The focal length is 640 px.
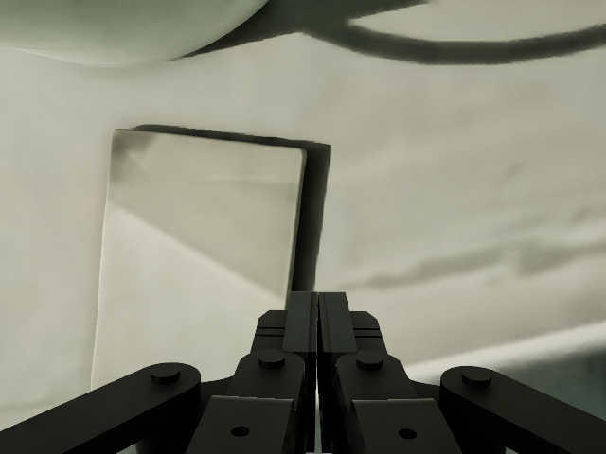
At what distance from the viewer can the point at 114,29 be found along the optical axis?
21.1 cm

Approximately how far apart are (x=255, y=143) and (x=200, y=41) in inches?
1.98

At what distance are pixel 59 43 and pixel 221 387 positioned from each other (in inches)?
5.91

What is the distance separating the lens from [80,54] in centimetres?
24.5

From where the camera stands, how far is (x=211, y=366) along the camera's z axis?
0.973 feet

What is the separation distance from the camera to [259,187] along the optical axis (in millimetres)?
286

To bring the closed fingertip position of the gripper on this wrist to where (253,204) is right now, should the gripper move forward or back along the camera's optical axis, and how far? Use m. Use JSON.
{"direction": "forward", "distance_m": 0.134}

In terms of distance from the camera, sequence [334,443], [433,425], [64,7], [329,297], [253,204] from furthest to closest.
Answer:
1. [253,204]
2. [64,7]
3. [329,297]
4. [334,443]
5. [433,425]

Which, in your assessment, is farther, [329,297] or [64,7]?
[64,7]

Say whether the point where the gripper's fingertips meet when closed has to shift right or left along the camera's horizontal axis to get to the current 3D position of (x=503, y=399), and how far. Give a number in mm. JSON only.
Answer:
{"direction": "right", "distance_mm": 29}

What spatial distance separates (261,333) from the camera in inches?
5.51

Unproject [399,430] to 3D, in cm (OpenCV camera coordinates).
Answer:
(1.3, 2.7, 8.5)

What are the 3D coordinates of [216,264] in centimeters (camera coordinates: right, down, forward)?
(-4.0, 1.7, 29.2)

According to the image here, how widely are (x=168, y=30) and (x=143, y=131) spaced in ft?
0.209

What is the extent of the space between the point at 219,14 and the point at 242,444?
0.681 ft

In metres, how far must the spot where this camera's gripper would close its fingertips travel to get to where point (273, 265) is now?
0.136

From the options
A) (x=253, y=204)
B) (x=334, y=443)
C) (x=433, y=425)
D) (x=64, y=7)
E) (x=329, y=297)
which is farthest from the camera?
(x=253, y=204)

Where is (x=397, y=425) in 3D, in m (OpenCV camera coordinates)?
(0.013, 0.027, 0.087)

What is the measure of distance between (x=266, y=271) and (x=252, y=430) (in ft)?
0.673

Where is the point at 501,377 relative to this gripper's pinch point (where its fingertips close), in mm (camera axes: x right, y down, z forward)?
(31, -1, -43)

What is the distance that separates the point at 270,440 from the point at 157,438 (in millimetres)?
31

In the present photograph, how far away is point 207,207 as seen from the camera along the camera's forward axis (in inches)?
11.41

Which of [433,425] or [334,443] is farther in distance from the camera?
[334,443]

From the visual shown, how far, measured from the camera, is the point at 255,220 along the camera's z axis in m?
0.288

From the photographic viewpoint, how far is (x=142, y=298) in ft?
0.976

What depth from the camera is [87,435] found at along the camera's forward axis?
0.092 metres

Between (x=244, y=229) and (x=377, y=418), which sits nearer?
(x=377, y=418)
